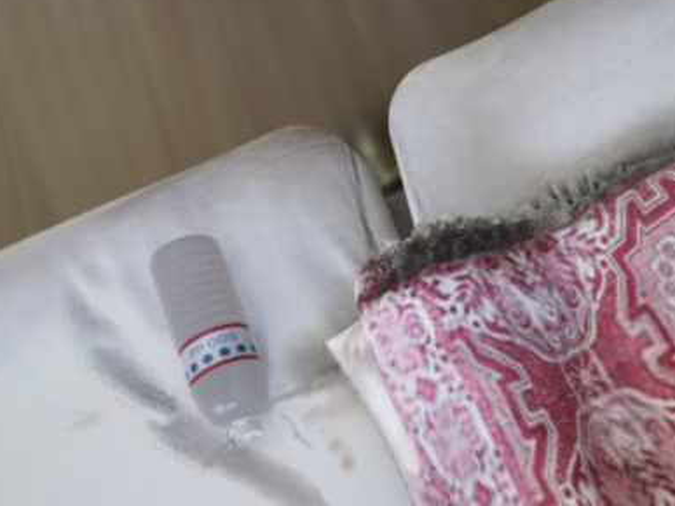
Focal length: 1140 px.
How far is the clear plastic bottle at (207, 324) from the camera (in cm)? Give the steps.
Real span ≈ 17.4 cm
Endpoints: (176, 239), (241, 418)
Span in the image = √((241 - 176)² + (418 - 239)²) = 190 px
Depth = focal length · real span / span in the image = 1140 · 17.4 / 190 = 104.4 cm
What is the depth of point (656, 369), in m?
0.864
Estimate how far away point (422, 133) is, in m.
1.064
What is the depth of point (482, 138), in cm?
103.5
